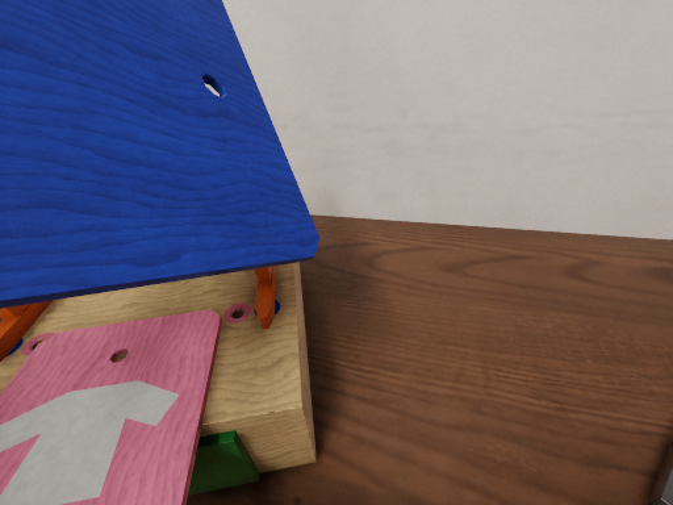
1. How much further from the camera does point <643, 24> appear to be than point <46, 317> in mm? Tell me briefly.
About 48 millimeters further away.
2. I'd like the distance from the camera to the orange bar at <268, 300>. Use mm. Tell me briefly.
221 millimeters or so.
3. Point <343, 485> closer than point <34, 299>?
nope
